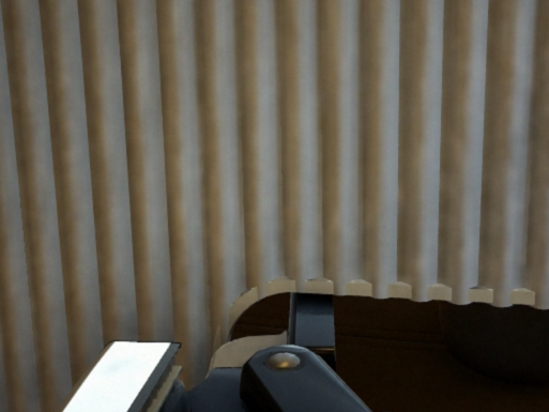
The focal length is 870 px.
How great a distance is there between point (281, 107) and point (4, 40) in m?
0.046

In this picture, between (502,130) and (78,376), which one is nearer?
(502,130)

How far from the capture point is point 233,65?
0.437 feet

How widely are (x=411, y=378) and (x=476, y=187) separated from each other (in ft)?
0.627

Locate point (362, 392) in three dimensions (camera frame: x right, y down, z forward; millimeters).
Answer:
(30, 64, 299)

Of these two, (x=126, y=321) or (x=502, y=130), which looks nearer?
(x=502, y=130)

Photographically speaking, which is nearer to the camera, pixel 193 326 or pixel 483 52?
pixel 483 52

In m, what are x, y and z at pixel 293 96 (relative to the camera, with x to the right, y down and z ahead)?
(0.003, -0.017, 0.131)

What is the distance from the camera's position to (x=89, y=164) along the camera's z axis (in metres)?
0.143

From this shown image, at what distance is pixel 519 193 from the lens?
0.130 m

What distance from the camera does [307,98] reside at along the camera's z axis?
132mm

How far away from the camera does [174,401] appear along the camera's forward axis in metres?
0.112

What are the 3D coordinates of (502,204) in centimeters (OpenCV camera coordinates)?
(3.5, 0.0, 13.0)

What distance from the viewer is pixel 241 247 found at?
0.142 metres

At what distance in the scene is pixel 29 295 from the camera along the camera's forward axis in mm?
152

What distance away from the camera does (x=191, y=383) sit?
14.9cm

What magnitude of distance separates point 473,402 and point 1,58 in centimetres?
21.2

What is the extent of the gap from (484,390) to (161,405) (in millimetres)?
218

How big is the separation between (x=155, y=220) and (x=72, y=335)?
0.090 ft

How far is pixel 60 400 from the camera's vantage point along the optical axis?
0.511ft

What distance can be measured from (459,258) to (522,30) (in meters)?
0.036
